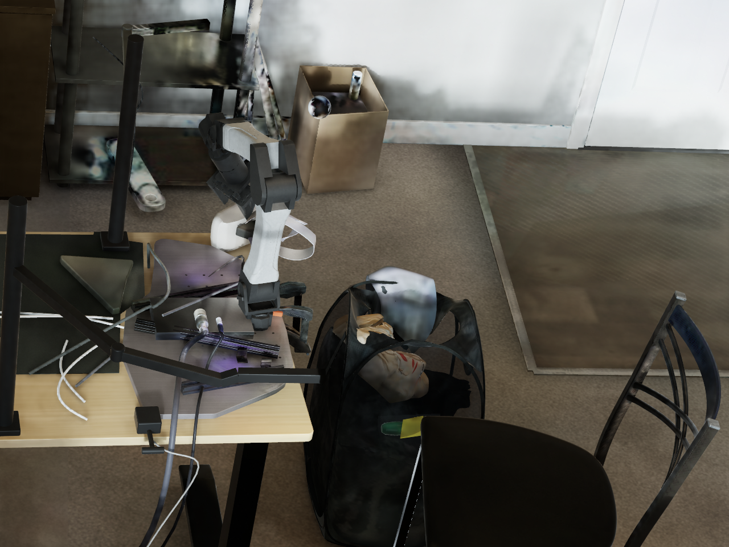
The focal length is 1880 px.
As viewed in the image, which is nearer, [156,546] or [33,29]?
[156,546]

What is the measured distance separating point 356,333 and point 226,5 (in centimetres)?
161.3

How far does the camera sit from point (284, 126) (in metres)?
6.128

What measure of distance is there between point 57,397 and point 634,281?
255.5cm

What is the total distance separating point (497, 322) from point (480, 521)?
4.743ft

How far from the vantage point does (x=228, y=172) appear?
4.105 metres

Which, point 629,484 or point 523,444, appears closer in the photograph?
point 523,444

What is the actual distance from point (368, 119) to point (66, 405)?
7.659 feet

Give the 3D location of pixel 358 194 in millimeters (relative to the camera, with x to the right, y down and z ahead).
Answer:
(-19, -252, 5987)

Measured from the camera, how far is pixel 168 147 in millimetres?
5941

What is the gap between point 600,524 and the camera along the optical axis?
4248 millimetres

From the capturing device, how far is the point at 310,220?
5.829 metres

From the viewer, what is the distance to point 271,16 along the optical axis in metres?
5.880

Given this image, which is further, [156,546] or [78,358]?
[156,546]

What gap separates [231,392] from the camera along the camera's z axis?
3848mm

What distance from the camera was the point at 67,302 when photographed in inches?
131.06

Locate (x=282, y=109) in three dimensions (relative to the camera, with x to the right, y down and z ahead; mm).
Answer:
(-268, -535, 6104)
